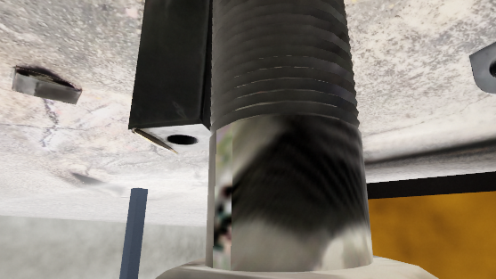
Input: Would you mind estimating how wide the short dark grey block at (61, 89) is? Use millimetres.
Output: About 70 mm.
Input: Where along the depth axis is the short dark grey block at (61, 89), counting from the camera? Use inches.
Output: About 35.7 in.
